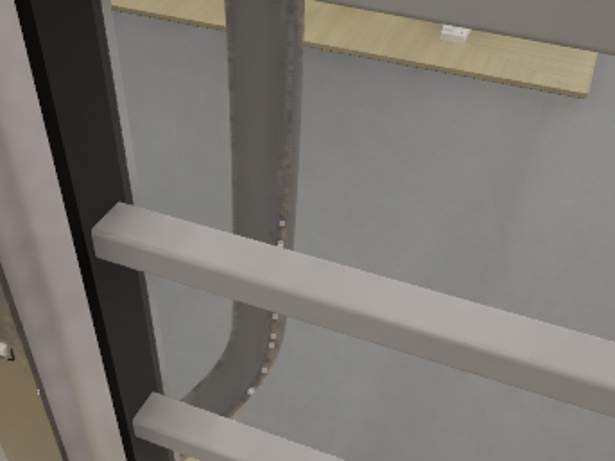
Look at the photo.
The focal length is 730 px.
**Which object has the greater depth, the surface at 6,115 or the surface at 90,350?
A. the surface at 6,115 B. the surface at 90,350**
B. the surface at 90,350

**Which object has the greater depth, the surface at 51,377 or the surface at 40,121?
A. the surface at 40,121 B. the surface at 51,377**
B. the surface at 51,377

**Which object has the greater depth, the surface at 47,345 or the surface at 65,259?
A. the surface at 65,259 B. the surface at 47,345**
B. the surface at 47,345

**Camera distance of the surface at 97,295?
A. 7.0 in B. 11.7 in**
A. 7.0 in

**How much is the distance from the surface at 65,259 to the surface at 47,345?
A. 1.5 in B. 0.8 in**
A. 1.5 in

